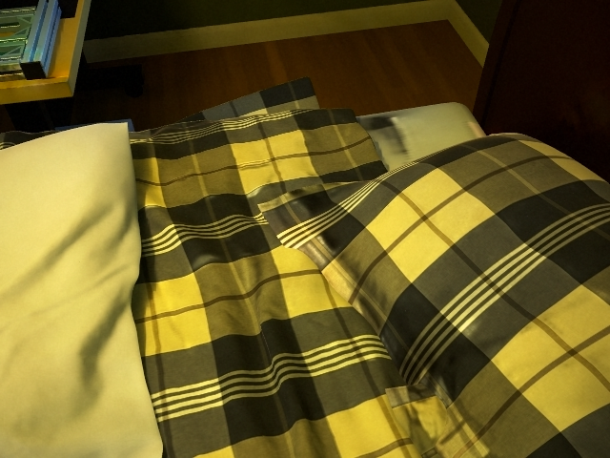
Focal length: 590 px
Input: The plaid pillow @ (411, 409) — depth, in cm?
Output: 75.7
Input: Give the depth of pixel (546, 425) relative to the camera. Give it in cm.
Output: 60.6
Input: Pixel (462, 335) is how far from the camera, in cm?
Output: 76.8
